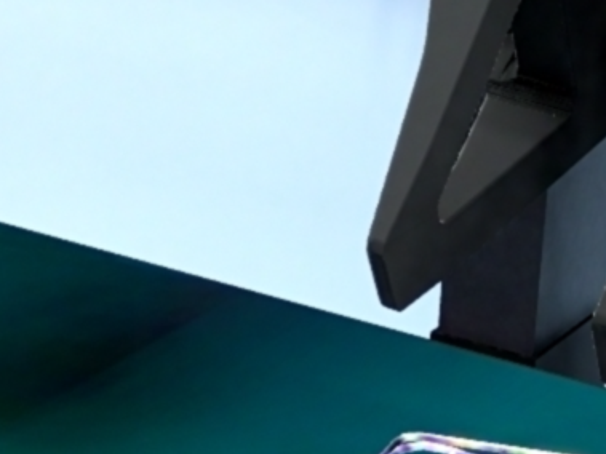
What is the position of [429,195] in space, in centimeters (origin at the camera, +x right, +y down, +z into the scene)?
(1.9, -0.5, 34.1)

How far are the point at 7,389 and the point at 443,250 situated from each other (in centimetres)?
15.0

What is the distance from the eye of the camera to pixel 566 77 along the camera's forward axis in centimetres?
37.9

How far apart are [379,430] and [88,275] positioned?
0.099 meters

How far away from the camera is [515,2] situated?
0.351 m

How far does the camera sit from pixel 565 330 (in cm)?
99.6

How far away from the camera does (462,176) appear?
14.26 inches

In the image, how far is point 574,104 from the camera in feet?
1.253

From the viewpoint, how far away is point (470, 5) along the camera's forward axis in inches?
13.56

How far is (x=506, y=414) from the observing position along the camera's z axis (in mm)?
472

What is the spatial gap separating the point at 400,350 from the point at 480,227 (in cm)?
14.3

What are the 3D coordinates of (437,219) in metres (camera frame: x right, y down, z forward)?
(0.020, -0.001, 0.346)

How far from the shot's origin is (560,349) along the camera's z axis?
3.247 feet

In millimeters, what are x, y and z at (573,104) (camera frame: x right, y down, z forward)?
(45, -20, 382)

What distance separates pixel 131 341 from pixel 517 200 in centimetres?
15.0

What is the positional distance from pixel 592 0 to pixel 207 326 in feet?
0.520

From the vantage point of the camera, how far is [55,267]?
53.6 centimetres
